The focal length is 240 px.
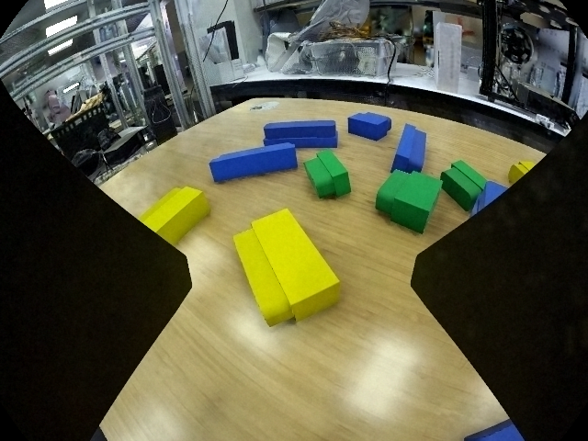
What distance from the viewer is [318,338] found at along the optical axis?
0.162 metres

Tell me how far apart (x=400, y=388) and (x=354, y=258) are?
0.395ft

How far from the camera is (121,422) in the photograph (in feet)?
0.353

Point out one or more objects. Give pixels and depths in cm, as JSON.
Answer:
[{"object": "green block", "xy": [329, 174], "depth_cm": 26.7}, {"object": "long blue block", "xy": [275, 157], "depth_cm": 32.8}, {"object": "white box", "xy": [452, 32], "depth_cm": 39.4}, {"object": "bin", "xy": [362, 55], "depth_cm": 62.7}, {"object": "yellow block", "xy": [272, 243], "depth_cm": 19.6}]

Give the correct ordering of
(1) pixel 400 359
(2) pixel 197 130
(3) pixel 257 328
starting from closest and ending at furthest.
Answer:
(1) pixel 400 359
(3) pixel 257 328
(2) pixel 197 130

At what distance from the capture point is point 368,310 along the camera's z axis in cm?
17.2

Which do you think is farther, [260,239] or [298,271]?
[260,239]

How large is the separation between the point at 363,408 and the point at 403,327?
2.68 inches

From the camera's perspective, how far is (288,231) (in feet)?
0.668

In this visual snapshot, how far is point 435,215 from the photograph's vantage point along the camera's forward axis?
0.236 meters

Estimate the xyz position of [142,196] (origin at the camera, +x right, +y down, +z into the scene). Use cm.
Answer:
(-26.7, -4.3, 36.1)

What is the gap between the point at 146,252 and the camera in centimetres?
4.7

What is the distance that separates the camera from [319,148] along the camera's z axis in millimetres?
384

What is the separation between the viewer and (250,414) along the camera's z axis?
0.123 metres

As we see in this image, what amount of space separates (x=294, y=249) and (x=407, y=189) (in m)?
0.134

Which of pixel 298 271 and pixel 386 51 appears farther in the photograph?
pixel 386 51

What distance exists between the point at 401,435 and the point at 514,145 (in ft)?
1.865

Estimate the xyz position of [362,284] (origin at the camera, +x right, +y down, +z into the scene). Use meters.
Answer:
(0.058, 0.054, 0.191)
